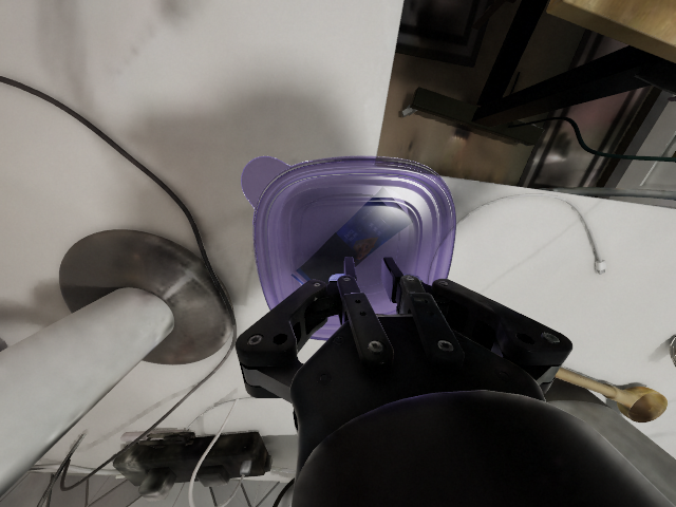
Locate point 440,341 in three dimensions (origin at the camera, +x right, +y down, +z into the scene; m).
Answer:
(0.038, 0.032, 0.072)

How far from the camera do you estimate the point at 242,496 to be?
398mm

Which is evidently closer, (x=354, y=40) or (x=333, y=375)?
(x=333, y=375)

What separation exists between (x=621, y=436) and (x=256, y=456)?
1.654ft

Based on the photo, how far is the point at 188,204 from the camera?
0.673ft

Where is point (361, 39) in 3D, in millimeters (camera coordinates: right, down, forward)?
(19, -173, 159)

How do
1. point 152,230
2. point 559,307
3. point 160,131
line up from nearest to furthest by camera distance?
point 160,131
point 152,230
point 559,307

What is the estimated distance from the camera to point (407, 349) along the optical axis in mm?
76

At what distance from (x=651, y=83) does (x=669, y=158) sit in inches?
6.41

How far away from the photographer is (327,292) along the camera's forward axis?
0.396ft

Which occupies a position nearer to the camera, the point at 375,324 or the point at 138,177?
the point at 375,324

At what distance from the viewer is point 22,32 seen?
154 millimetres

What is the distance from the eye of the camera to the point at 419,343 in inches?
3.11

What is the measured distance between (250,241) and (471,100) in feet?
4.089

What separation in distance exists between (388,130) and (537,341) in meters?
1.117

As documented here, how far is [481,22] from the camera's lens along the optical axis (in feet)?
1.558

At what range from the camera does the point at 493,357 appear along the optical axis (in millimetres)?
73
